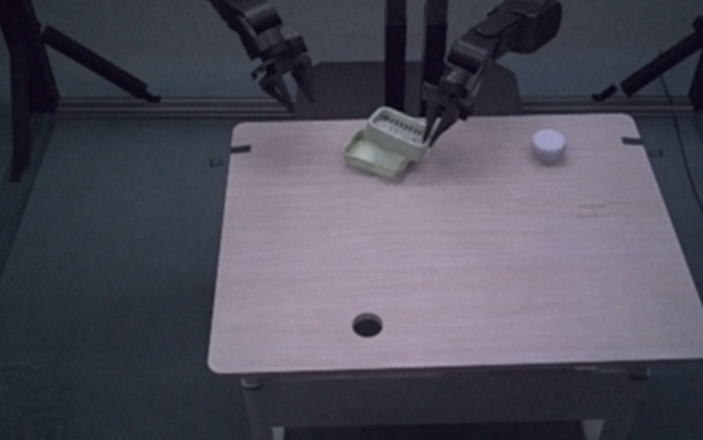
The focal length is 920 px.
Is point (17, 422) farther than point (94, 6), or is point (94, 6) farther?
point (94, 6)

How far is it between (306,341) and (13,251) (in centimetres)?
128.9

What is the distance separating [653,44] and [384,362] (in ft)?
6.736

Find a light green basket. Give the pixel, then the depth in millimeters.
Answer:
[393,143], 1684 millimeters

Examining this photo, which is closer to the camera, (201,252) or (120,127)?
(201,252)

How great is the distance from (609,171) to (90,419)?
1254mm

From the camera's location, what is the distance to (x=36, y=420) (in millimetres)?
2088

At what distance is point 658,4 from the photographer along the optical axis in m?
3.218

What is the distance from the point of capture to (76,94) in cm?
291.0

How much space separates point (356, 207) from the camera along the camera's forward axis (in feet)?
5.460

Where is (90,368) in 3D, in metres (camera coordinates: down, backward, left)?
(0.347, -2.184, 0.613)

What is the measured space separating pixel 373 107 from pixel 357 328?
0.599 meters

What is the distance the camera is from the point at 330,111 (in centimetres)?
243.9

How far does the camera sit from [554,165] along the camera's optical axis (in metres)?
1.732

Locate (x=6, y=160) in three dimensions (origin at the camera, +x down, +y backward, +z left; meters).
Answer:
(-0.174, -2.700, 1.002)

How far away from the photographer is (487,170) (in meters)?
1.727

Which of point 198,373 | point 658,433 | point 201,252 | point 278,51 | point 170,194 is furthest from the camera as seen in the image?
point 170,194

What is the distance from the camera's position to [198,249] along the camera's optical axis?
2440 mm
